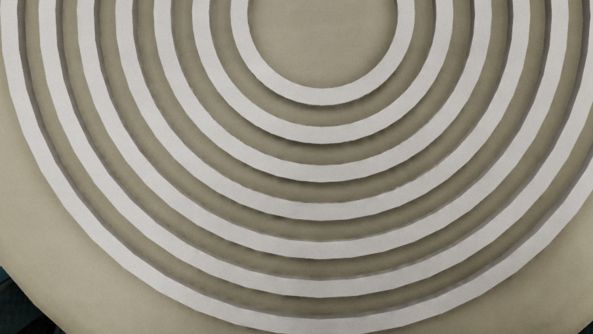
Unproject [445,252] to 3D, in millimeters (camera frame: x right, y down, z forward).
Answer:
(21, 12, 71)

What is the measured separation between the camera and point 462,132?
7.3 centimetres

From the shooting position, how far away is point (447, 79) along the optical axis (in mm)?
73

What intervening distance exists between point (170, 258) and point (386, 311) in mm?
32

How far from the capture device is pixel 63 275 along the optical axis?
0.075 metres

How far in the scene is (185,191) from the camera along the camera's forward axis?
0.245 ft

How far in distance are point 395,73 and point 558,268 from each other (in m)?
0.037

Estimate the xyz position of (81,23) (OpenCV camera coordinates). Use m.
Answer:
(-0.031, -0.021, 0.073)

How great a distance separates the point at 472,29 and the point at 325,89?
2.3 centimetres

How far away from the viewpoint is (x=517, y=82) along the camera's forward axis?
0.233ft

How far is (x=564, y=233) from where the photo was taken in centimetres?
7.3

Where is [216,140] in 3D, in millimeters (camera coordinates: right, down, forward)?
(-11, -4, 72)

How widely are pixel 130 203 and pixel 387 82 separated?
0.135ft

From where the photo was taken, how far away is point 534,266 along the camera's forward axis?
0.239 ft

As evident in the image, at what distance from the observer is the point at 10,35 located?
73 millimetres

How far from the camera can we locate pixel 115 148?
0.246 ft

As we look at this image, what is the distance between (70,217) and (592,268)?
7.7 centimetres
